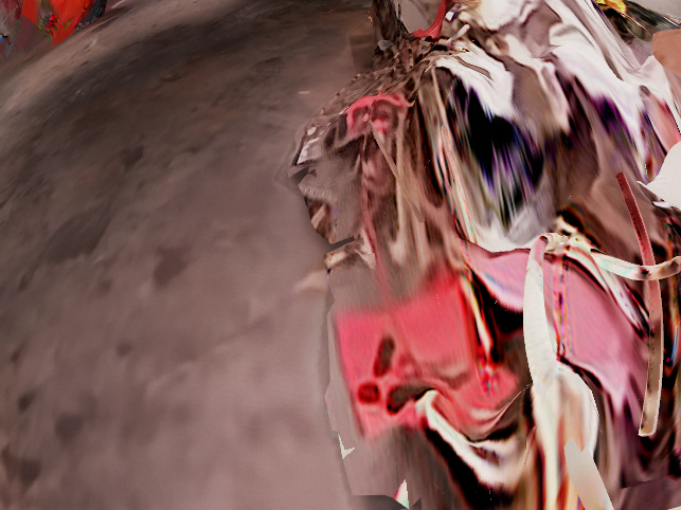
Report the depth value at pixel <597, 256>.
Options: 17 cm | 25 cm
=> 25 cm
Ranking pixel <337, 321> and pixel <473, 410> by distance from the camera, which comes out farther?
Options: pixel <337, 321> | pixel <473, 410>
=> pixel <337, 321>
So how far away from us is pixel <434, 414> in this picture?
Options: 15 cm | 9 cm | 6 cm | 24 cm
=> 24 cm
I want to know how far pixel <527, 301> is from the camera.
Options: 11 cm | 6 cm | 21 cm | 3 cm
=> 21 cm
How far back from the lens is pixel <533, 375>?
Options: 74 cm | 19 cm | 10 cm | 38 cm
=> 19 cm
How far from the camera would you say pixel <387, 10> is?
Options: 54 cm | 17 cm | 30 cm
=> 54 cm
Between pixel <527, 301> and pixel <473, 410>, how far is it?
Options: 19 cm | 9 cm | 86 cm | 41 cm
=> 9 cm
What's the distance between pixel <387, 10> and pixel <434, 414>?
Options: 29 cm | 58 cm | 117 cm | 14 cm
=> 58 cm
